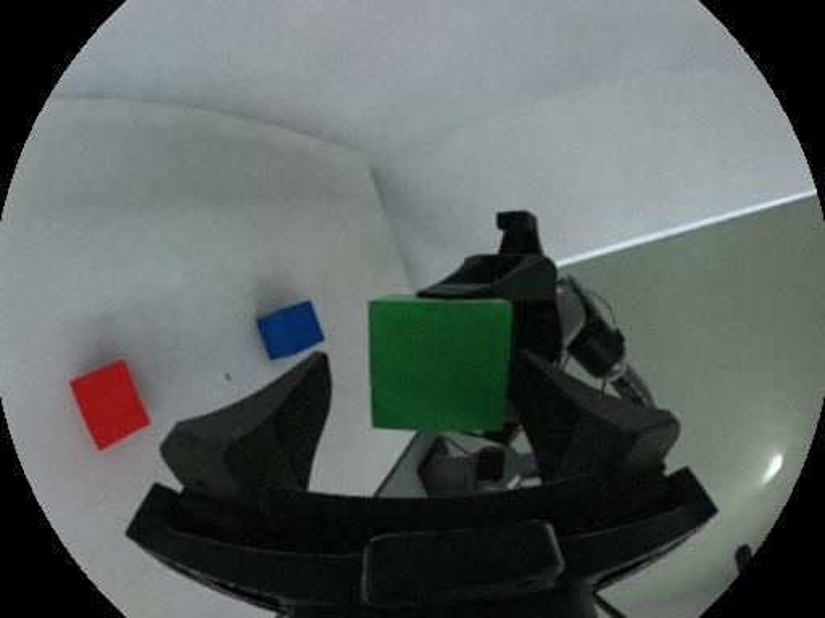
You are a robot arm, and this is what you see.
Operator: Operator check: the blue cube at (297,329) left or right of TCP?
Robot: Left
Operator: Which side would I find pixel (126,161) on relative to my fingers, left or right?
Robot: Left
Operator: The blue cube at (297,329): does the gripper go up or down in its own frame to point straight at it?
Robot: Down
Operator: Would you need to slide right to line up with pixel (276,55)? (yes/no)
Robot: No
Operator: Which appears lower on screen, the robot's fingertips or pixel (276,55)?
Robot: The robot's fingertips
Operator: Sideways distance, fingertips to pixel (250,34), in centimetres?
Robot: Left by 17.5 cm
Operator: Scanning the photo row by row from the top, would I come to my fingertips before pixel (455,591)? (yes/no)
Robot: Yes
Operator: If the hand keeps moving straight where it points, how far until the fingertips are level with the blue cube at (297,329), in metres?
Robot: Approx. 0.161 m
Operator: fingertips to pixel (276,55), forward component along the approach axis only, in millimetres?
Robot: Approx. 233 mm
